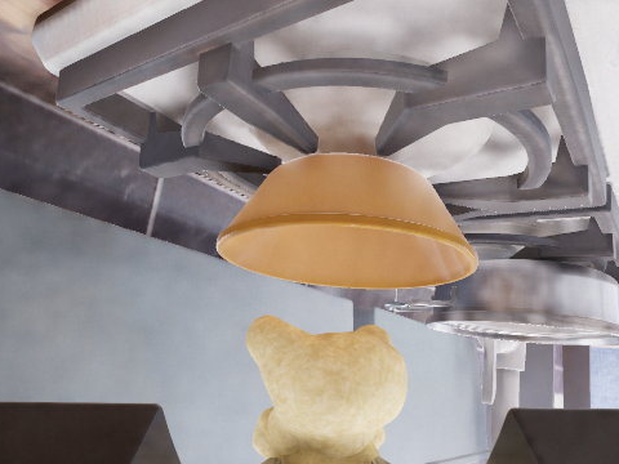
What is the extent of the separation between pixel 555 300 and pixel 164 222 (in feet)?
0.61

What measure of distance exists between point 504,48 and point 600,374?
1025 mm

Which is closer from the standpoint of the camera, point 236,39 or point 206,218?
point 236,39

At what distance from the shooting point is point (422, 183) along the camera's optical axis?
136mm

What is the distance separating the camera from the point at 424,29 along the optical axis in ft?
0.37

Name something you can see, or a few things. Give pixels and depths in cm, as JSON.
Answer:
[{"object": "yellow stuffed duck", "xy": [302, 369], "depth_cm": 12.8}, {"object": "silver metal pot", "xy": [490, 299], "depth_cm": 21.4}]

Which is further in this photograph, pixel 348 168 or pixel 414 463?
pixel 414 463

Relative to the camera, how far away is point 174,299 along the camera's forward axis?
0.676 feet

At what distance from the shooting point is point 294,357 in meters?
0.13

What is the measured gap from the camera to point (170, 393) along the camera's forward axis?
7.81 inches

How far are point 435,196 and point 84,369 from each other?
13.3cm

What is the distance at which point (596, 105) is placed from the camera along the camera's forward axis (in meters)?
0.13

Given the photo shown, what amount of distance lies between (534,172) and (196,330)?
0.15 meters

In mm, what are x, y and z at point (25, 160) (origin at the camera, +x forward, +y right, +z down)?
(194, -111, -28)

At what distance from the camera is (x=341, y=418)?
126 millimetres

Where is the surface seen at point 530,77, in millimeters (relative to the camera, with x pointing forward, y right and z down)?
(93, 43, -30)

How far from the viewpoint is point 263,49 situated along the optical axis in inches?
5.06

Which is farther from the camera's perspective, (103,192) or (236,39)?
(103,192)
